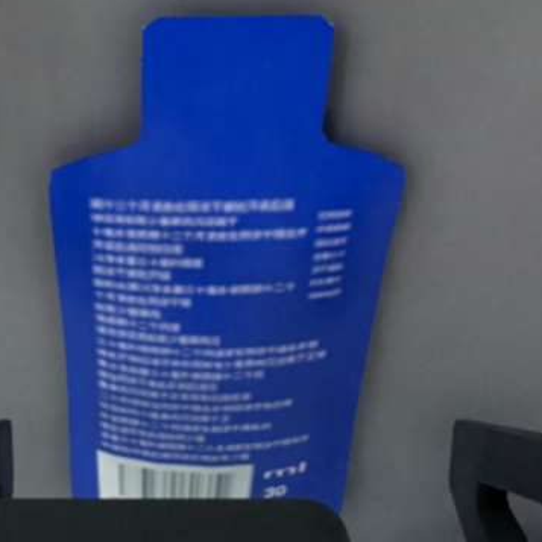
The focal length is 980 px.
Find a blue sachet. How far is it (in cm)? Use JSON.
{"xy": [222, 266], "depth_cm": 18.8}
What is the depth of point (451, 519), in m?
0.25
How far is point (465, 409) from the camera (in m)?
0.23
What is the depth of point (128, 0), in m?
0.16
